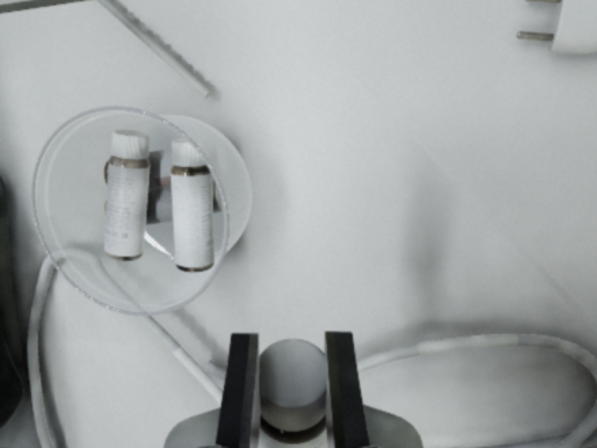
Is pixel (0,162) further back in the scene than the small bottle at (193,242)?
Yes.
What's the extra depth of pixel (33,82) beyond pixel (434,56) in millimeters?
52
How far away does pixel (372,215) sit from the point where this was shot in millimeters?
340
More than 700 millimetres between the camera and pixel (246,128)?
No.
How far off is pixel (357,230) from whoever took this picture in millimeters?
344
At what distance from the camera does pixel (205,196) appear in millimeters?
313
